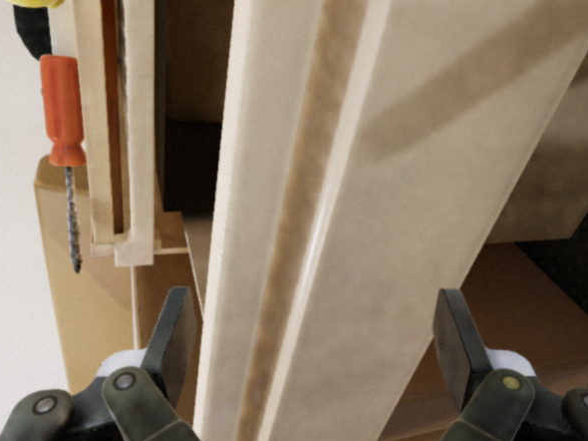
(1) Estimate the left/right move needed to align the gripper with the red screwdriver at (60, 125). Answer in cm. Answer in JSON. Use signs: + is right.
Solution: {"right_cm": -20.4}
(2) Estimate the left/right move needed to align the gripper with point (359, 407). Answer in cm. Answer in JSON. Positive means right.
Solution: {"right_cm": 3.3}
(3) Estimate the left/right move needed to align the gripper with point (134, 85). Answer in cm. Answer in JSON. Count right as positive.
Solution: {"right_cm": -13.2}
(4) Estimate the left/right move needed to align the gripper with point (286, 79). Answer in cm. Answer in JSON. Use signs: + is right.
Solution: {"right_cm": -1.0}
